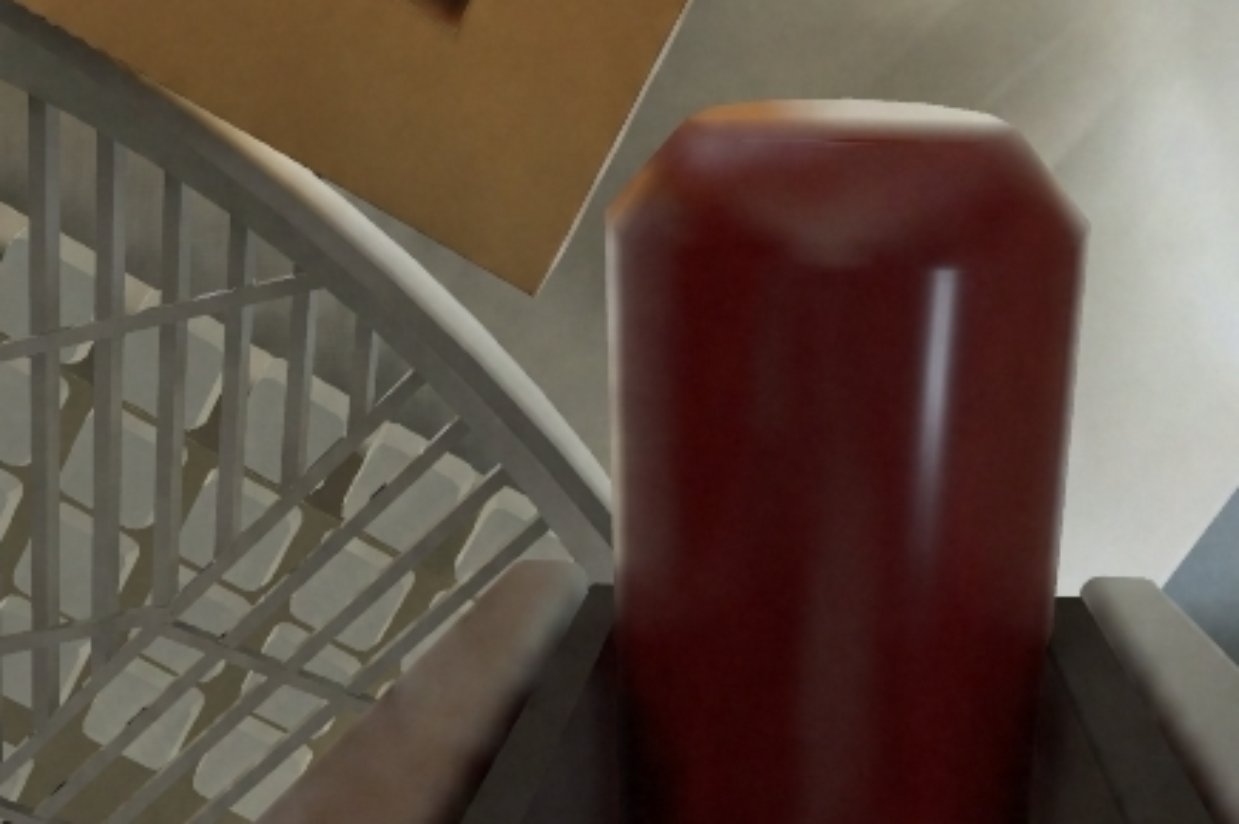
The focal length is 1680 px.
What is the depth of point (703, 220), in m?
0.07
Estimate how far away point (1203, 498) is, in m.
0.27
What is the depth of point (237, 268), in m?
0.22
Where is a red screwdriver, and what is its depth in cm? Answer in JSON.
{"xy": [868, 544], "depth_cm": 6.8}
